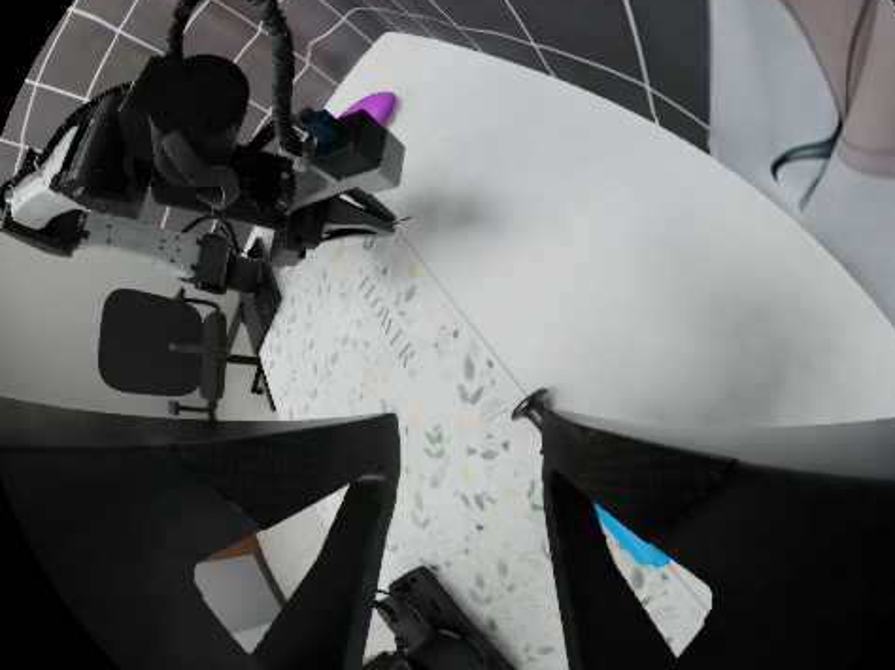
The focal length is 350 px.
Needed: the hand-frame displacement taking the fingertips to the point at (516, 19). [centimeters] Round it. That's 3 centimetres right, 25 centimetres up and 20 centimetres forward.
Determine if the end effector, advanced 17 centimetres along its pointing direction, would still be short of the point at (548, 63). Answer yes or no. Yes.
In the tool frame, what's the up-or-down component of the offset to the point at (548, 63) from the tool axis in centimeters? Round it. It's 23 centimetres up.
how far the point at (463, 427) from gripper fingers
[centimeters] Round it. Estimated at 23 centimetres.
Quick one: is the point at (548, 63) leftward of the tool tip? Answer yes or no. No.
